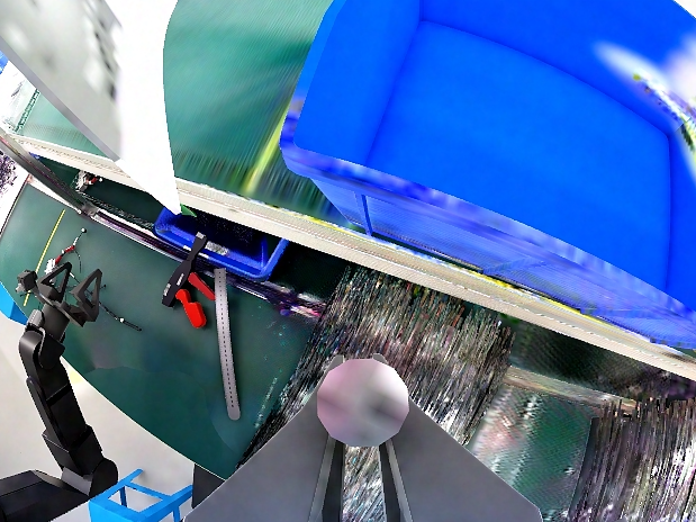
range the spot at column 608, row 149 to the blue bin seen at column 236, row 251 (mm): 731
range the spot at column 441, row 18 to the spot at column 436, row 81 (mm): 107
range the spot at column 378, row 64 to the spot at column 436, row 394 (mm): 534
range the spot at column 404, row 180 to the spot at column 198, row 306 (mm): 635
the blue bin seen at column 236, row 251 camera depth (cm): 71.4
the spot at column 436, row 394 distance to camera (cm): 53.9
